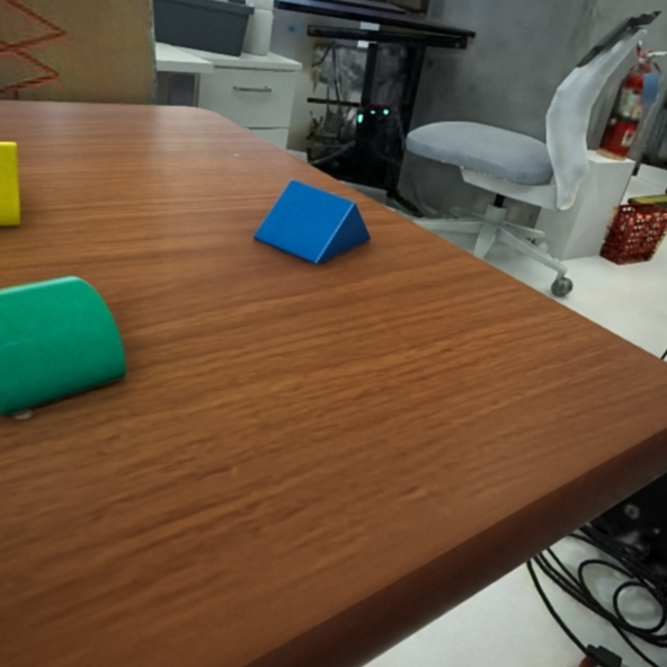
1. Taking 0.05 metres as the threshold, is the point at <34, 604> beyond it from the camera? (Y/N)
Y
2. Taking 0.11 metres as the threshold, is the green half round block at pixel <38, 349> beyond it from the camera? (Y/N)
Y
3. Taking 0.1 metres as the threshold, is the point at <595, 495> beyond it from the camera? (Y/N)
Y
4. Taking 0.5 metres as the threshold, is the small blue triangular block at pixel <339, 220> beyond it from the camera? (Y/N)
N
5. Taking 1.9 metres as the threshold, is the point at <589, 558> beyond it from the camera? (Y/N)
N
